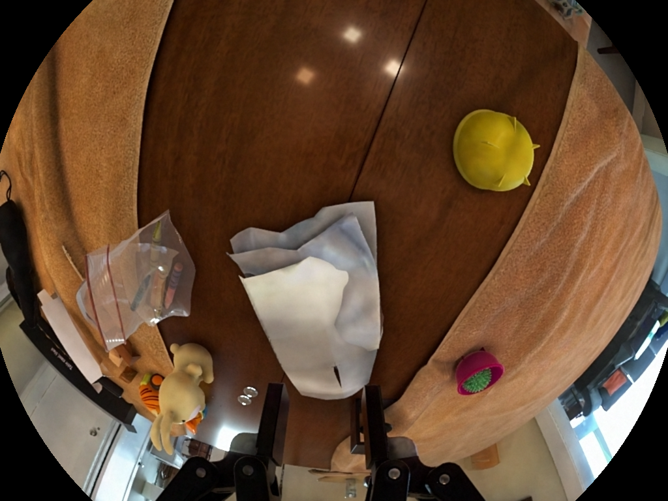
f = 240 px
> Could you work out the distance between the yellow bowl at <486, 158> and the white long box at <79, 344>? Reply in plain English.
I get 21 in.
> Could you work out the distance between the point at <301, 191> and the crumpled white sheet at <325, 291>? Reply in plain English.
I get 3 in.
> Could you work out the distance between the point at <319, 291> and the clear plastic bag at <148, 280>? Reply in plain English.
I get 6 in.
> Could you work out the distance between the orange towel at <551, 314> and the cream bunny toy at <175, 391>? Reply in plain English.
I get 17 in.
> Could you work out the distance between the point at <528, 408> and the point at <246, 159>? Reply in plain English.
I get 30 in.
> Could you work out the distance between the point at <284, 85> and the point at <560, 286>? Reply in plain English.
I get 13 in.
> What is the distance between the camera and the crumpled white sheet at <325, 291>? Reply in plain English.
Somewhere near 7 in.
> Give the depth of the yellow bowl at <486, 158> relative to the camera. Reply in plain English.
About 5 in from the camera.
